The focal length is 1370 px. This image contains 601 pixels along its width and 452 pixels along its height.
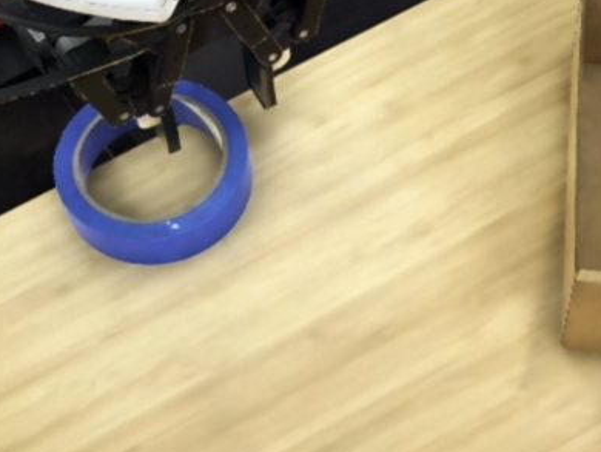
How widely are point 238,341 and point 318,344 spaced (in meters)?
0.040

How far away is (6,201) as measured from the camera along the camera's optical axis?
1.713 m

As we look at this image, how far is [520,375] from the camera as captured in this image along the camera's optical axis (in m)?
0.659

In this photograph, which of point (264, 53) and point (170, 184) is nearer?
point (264, 53)

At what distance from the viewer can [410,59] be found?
75.9cm

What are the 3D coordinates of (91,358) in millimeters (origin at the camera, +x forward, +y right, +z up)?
(679, -104, -66)

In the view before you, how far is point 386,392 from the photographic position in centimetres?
65.9

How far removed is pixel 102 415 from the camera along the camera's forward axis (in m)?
0.663

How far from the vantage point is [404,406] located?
0.655 metres

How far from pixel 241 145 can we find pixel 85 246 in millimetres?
97

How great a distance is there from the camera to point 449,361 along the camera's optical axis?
2.181ft

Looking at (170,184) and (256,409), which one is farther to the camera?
(170,184)

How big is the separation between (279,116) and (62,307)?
0.158 meters

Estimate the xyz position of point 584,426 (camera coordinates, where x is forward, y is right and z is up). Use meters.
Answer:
(0.644, 0.130, -0.092)

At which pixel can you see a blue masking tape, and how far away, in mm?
[130, 242], 686 mm

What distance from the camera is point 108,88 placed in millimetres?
633

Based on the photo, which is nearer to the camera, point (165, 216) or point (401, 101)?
point (165, 216)

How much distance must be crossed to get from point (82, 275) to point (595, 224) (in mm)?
261
